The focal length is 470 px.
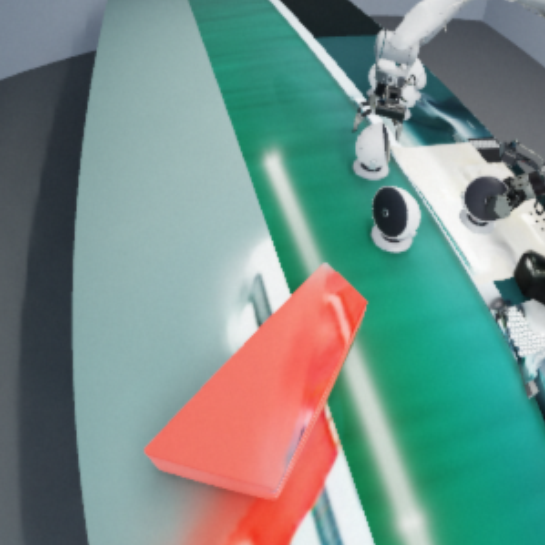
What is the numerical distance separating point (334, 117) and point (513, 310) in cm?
80.4

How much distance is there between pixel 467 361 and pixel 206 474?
53.7 cm

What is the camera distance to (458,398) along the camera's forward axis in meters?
0.80

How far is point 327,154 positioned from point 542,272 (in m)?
0.65

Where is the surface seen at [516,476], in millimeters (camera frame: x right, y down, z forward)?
(435, 351, 691)

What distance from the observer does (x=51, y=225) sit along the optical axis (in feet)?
7.38

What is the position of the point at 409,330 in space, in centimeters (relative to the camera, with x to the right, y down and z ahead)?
(27.1, 11.2, 89.4)

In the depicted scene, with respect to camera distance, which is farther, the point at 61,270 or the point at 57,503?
the point at 61,270

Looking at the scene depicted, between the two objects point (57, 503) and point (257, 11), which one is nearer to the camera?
point (57, 503)

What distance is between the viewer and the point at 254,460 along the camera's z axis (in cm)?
64.8

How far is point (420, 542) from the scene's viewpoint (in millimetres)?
633

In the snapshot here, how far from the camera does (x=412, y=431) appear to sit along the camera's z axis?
76.0 centimetres

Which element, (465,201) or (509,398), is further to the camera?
(465,201)

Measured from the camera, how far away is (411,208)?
0.94m

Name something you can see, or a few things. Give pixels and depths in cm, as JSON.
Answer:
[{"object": "white dome", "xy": [369, 146], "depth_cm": 111.6}, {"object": "green conveyor belt", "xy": [420, 383], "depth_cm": 81.9}, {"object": "red block", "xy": [241, 449], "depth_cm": 66.0}]

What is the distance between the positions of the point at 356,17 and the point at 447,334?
5.825ft

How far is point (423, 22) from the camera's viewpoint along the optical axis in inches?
38.22

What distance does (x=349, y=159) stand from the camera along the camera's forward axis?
124.9 cm
